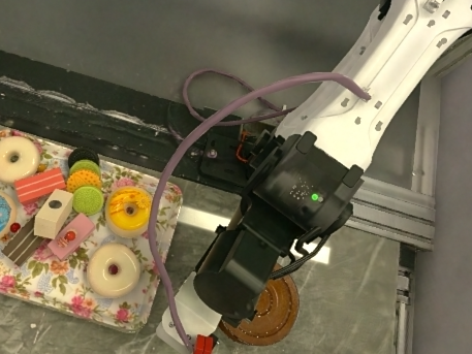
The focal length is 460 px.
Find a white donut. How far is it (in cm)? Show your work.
Location: (5, 153)
Edges: (3, 139), (22, 178)
Size in the image = √((22 − 3)² + (178 − 139)²) = 43 px
Physical size ≈ 6.5 cm
Depth = focal length × physical size ÷ size in the image = 460 × 6.5 ÷ 43 = 69.5 cm
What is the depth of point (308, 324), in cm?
67.8
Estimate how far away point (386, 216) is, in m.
0.75
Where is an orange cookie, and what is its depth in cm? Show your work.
Location: (87, 175)
Edges: (67, 182), (99, 178)
Size in the image = √((99 − 67)² + (182 − 178)²) = 32 px
Physical size ≈ 4.7 cm
Depth = focal length × physical size ÷ size in the image = 460 × 4.7 ÷ 32 = 67.6 cm
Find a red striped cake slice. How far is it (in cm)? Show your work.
Location: (41, 188)
Edges: (16, 190), (61, 175)
Size in the image = √((61 − 16)² + (190 − 175)²) = 47 px
Physical size ≈ 6.4 cm
Depth = focal length × physical size ÷ size in the image = 460 × 6.4 ÷ 47 = 62.6 cm
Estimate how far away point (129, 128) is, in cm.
73.4
